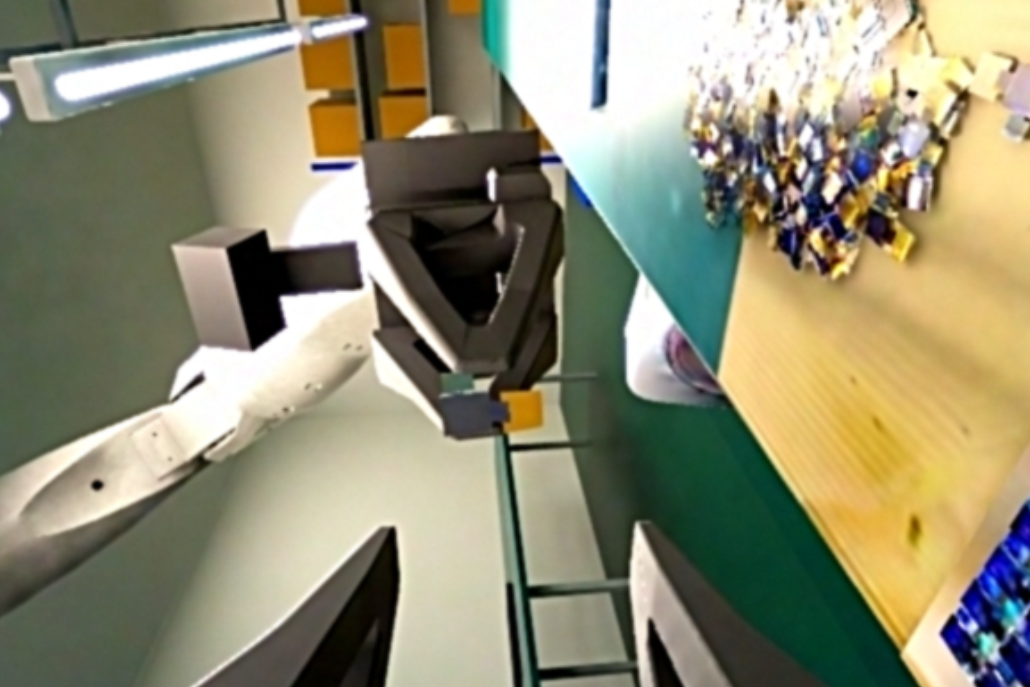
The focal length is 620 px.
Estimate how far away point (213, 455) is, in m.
0.619
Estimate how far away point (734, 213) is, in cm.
36.3
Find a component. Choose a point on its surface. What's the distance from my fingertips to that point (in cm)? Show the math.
Where the fingertips would meet: pixel (513, 553), depth ≈ 10.9 cm
Component: pixel (475, 404), depth ≈ 15.7 cm
Forward = object depth − fingertip depth = 15.7 − 10.9 = 4.8 cm
Right of the fingertips ≈ -0.9 cm
Down from the fingertips ≈ -1.8 cm
Distance = √(forward² + right² + down²) = √(4.8² + (-0.9)² + (-1.8)²) = 5.2 cm
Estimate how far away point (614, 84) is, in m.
0.643
